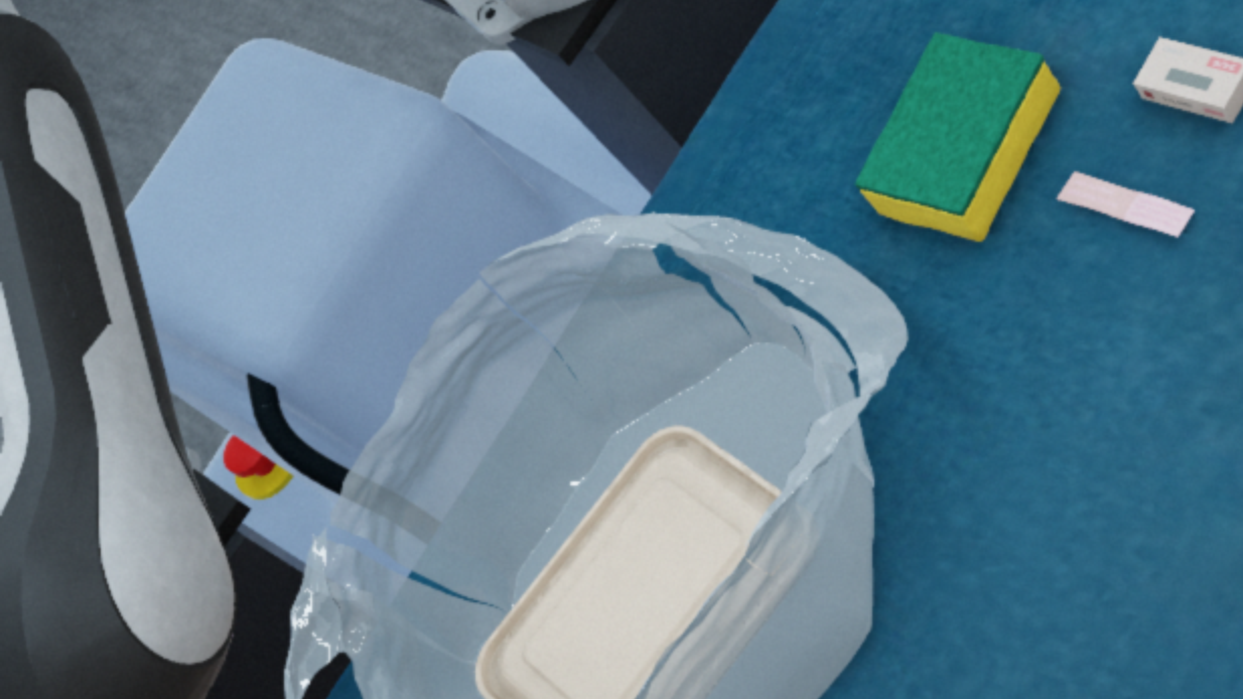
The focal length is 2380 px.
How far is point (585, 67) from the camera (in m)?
1.507
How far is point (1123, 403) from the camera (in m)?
1.169
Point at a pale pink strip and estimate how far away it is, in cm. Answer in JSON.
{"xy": [1100, 196], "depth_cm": 122.6}
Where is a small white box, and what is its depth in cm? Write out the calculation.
Location: (1227, 87)
Edge pixels: (1187, 110), (1204, 48)
Apparent size = sqrt((1204 - 1187)**2 + (110 - 48)**2) = 64 px
Actual size ~ 3.3 cm
Distance = focal length * actual size / apparent size = 2380 * 3.3 / 64 = 122.7 cm
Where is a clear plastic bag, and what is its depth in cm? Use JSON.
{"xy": [720, 691], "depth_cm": 108.1}
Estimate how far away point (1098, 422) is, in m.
1.171
